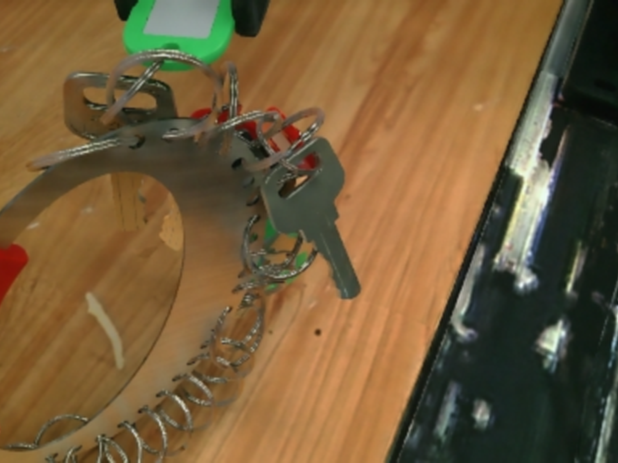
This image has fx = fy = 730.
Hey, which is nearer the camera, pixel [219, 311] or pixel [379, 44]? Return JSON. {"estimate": "pixel [219, 311]"}
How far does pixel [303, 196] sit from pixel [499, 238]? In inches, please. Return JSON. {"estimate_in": 5.8}
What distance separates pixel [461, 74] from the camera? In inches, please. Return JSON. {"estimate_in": 14.4}
